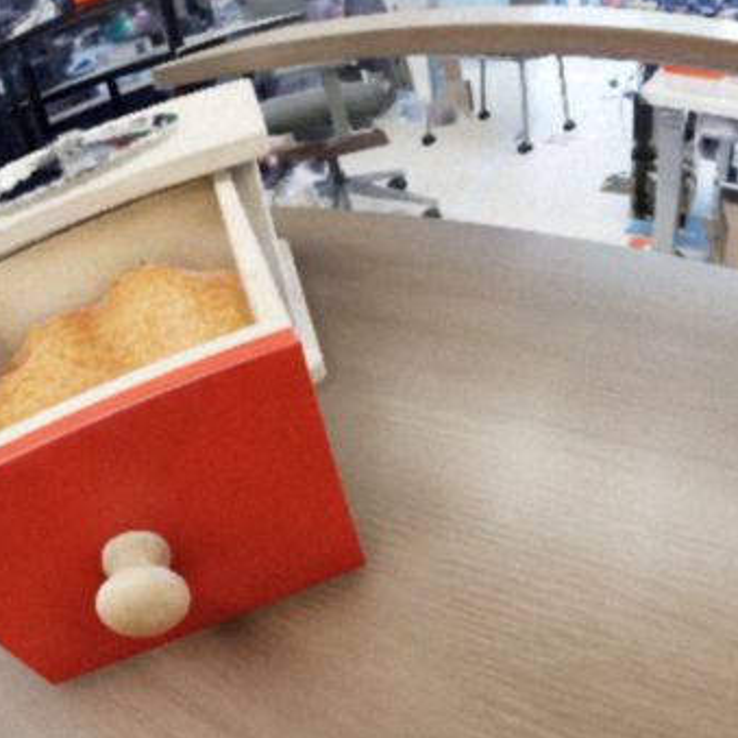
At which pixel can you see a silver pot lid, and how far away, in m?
[77, 160], 0.226 m

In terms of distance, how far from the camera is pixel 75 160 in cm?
22.6

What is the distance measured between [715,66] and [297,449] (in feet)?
0.705

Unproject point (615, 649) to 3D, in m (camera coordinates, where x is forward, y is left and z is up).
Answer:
(0.146, -0.066, -0.075)

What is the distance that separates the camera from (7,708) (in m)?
0.164

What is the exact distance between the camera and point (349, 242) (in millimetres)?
383

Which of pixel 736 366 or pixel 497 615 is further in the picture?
pixel 736 366

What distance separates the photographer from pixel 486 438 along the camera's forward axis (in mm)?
222

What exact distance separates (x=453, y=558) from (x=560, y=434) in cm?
6.6

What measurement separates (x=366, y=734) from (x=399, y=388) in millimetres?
143

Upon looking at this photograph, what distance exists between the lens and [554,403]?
0.756 ft

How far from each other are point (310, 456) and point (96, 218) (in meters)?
0.130

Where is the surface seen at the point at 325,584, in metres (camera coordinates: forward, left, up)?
(0.183, 0.014, -0.065)

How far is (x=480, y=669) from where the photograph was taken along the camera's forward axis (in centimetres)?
15.0

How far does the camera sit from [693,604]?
0.494 feet

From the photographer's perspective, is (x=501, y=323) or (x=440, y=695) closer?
(x=440, y=695)

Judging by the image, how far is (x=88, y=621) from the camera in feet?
0.513
